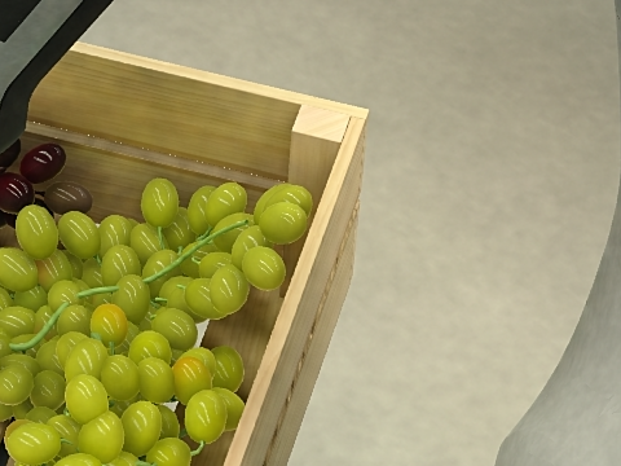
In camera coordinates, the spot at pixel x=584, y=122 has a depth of 2.47 meters.
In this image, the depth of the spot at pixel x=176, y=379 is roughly 1.57 meters.
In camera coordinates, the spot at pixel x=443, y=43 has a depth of 2.51 meters.
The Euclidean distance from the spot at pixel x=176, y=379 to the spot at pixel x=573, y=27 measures 1.03 meters.
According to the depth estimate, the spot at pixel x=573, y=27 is 2.53 meters from the camera.
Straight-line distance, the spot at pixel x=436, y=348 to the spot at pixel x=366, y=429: 0.09 meters.
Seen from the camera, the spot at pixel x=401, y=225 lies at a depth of 2.38 meters.
